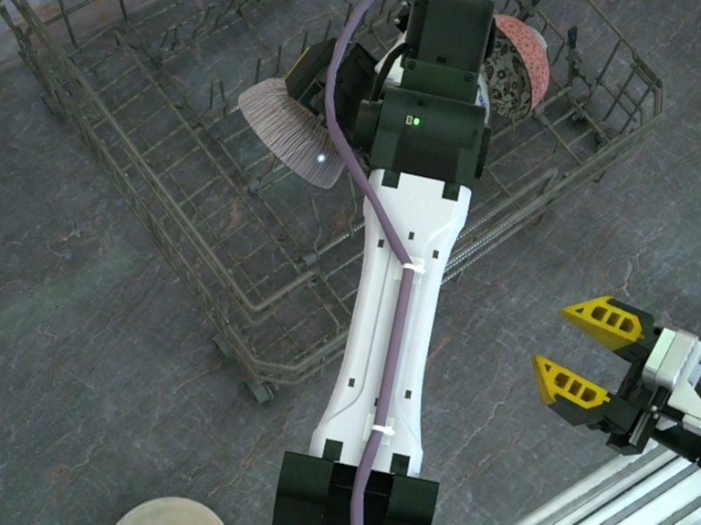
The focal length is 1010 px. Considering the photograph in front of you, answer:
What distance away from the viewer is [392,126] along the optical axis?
0.620 metres

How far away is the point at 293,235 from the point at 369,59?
32.0 cm

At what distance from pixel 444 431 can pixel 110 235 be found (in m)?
0.398

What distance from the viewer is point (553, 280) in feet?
3.470

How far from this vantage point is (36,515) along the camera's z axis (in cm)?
94.8

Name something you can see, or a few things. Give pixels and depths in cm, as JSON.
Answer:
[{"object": "grey wire dish rack", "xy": [238, 344], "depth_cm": 85.2}]

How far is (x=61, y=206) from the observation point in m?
1.060

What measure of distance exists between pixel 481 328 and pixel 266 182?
27.7cm

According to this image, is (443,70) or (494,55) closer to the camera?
(443,70)

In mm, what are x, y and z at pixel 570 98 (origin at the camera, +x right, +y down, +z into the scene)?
(241, -179, 1092)

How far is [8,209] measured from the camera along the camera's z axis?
105.6 centimetres

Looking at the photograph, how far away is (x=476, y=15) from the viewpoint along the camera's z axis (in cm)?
66.0

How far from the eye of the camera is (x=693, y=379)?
2.290 feet

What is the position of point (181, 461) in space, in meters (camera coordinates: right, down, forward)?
(-0.162, 0.191, 0.972)

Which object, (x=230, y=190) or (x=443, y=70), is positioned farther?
(x=230, y=190)

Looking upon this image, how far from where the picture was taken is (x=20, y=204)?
3.474 ft

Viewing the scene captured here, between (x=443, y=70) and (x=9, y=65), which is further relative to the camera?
(x=9, y=65)

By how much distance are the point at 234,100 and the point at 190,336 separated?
0.274m
